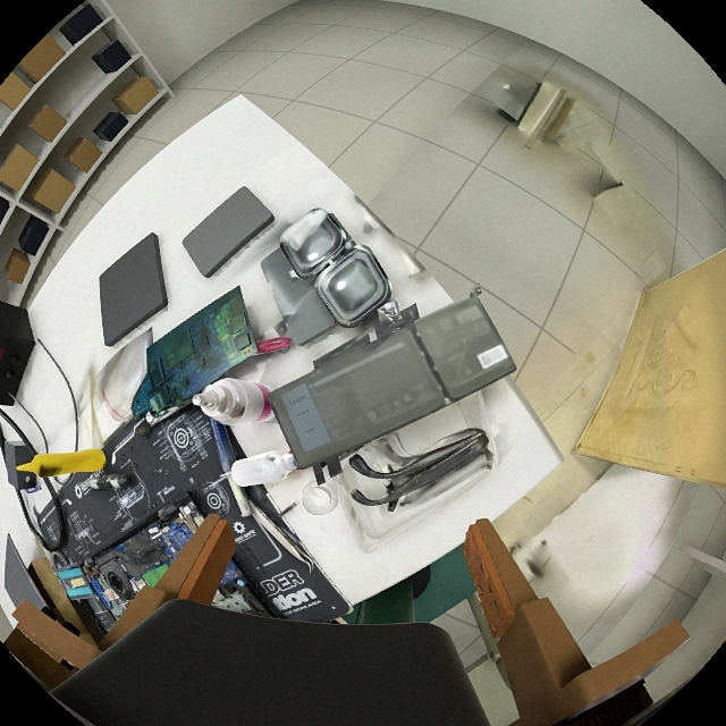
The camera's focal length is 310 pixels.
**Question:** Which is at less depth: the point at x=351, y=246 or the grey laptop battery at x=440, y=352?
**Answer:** grey laptop battery at x=440, y=352

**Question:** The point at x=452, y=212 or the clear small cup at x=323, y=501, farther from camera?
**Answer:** point at x=452, y=212

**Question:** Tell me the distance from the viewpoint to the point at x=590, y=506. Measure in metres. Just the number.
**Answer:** 0.993

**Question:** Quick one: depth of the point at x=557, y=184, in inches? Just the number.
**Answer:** 47.0

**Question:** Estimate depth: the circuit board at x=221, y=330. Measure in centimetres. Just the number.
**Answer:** 31.2

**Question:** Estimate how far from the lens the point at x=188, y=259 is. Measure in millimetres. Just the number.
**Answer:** 365

